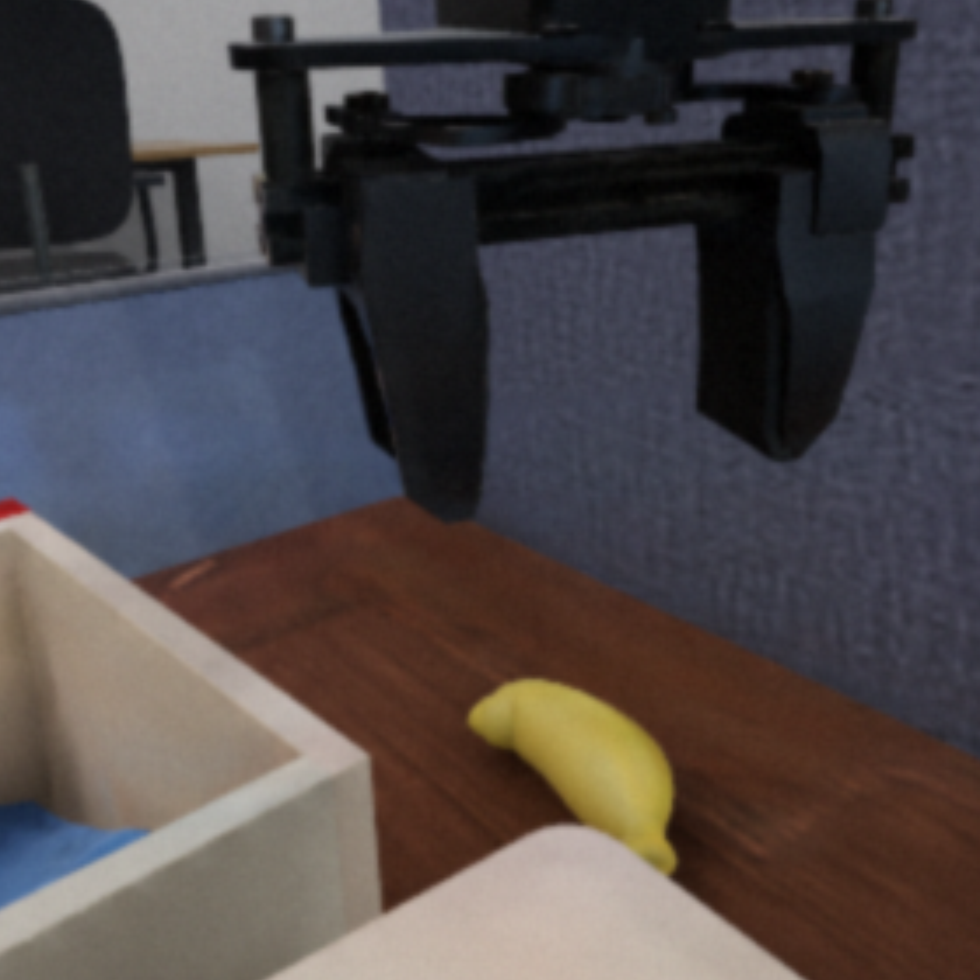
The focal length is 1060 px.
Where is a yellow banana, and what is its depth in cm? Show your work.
Location: (631, 771)
Endpoints: (563, 801), (631, 721)
Apparent span = √((631 - 563)² + (801 - 721)²) = 105 px
Real span ≈ 2.3 cm
Depth = focal length × real span / apparent span = 1060 × 2.3 / 105 = 23.2 cm
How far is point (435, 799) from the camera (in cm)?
25.2
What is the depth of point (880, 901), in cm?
21.6
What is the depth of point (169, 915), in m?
0.113
